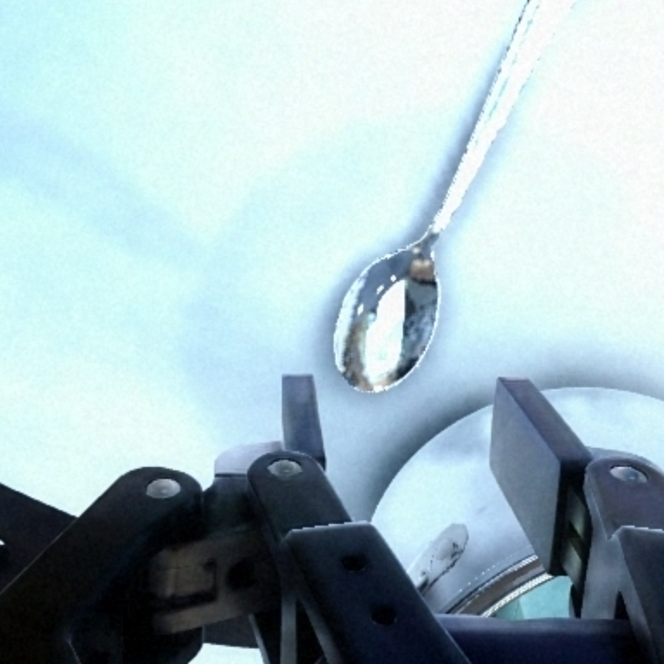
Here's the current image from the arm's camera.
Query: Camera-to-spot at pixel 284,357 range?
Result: 30.3 centimetres
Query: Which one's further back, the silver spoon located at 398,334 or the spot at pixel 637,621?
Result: The silver spoon located at 398,334
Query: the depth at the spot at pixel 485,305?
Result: 30.2 centimetres
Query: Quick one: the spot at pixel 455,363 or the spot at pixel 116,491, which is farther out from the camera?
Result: The spot at pixel 455,363
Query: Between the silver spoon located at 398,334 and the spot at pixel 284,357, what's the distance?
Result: 4.4 centimetres
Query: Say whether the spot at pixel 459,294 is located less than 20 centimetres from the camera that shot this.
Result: No
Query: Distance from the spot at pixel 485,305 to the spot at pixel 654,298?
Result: 6.2 centimetres
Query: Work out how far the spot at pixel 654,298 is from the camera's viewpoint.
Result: 30.7 centimetres
